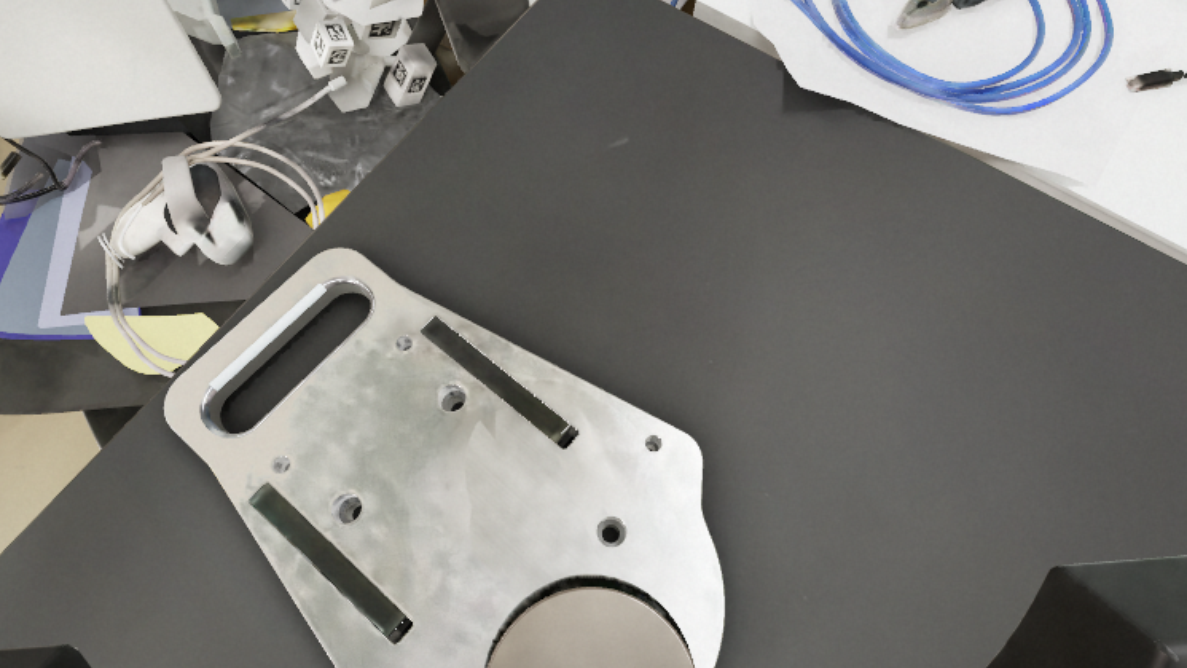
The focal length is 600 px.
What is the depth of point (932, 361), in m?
0.324
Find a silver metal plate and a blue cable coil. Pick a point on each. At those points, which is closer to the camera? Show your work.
Silver metal plate: at (517, 509), depth: about 27.8 cm
Blue cable coil: at (886, 67), depth: about 40.4 cm
Depths: 27.8 < 40.4
Answer: silver metal plate
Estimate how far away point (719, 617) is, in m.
0.264
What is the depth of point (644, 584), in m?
0.268
